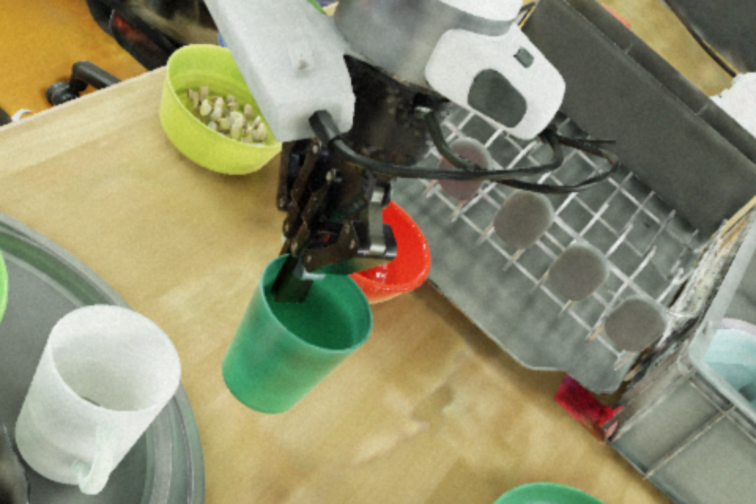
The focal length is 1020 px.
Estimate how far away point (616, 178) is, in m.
1.115
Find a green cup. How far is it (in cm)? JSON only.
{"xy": [329, 325], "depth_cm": 65.7}
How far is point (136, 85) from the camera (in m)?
0.852
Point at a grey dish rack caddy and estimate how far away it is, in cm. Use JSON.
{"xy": [698, 169], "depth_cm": 107.3}
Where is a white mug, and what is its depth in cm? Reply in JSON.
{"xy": [103, 399], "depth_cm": 62.3}
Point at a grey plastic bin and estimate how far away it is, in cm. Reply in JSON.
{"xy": [674, 437], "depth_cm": 83.9}
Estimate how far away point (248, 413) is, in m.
0.689
